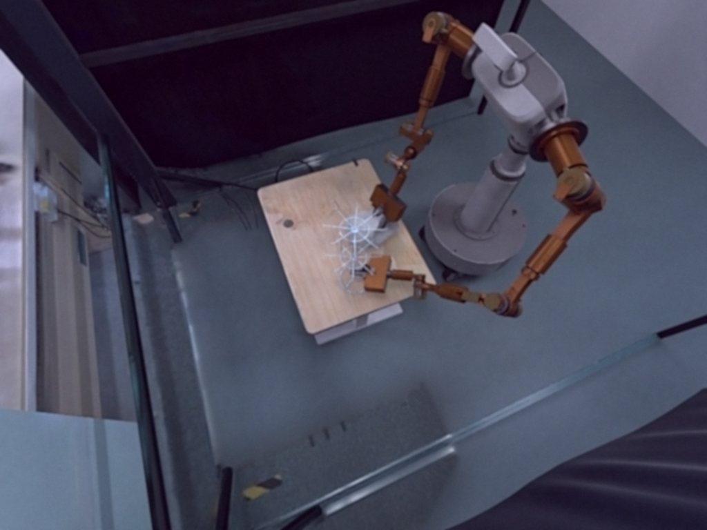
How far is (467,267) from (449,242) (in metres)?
0.169

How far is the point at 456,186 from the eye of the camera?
6.866 feet

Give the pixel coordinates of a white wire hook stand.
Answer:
(354, 229)

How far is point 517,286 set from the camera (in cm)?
113.9

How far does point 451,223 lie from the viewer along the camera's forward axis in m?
1.974

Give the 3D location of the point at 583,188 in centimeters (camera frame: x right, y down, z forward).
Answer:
(61.0, -20.4, 94.2)

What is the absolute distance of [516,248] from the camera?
1.914 meters

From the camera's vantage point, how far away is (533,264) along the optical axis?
1099mm

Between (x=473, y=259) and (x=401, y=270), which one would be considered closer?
(x=401, y=270)

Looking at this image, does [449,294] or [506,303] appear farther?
[449,294]

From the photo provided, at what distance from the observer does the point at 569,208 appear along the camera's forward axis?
100.7cm

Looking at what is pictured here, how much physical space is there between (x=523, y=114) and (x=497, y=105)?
10.3 centimetres

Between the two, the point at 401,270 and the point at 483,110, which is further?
the point at 483,110

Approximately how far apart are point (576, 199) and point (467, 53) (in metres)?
0.691

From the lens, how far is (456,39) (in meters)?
1.290

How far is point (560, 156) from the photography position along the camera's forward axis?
3.408ft

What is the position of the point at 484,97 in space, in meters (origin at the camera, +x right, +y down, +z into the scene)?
(1.000, -1.280, 2.719)

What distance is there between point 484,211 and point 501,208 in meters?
0.081
